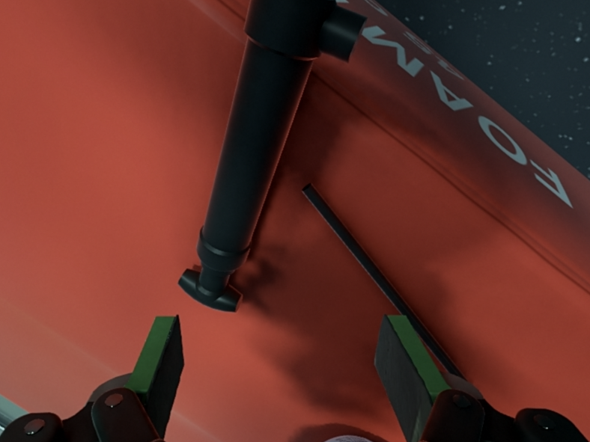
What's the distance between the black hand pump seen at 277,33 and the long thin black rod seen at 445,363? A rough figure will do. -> 24 centimeters
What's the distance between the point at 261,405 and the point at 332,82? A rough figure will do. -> 33 centimeters
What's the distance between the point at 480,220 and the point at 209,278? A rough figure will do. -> 17 centimeters
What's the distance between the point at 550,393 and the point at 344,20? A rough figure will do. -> 28 centimeters
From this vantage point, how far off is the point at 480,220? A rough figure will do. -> 22 centimeters
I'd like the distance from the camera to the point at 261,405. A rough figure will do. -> 38 centimeters
